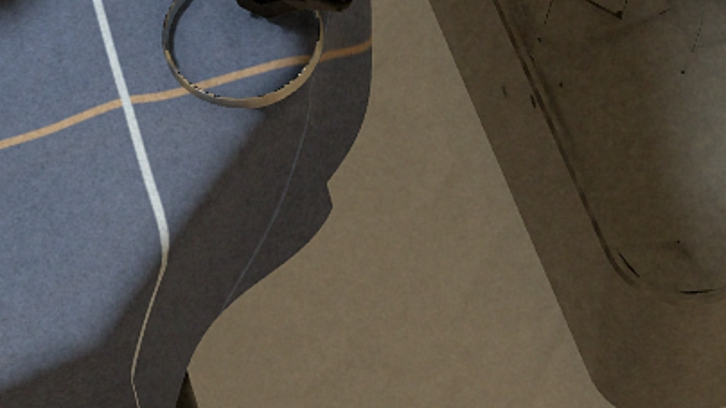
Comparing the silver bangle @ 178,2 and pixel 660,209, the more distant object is pixel 660,209.
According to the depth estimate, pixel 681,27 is 4 ft from the camera.
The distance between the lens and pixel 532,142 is 4 ft.
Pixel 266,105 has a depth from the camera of 3 ft.
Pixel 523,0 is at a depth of 4 ft.
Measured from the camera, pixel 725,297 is 4 ft away.
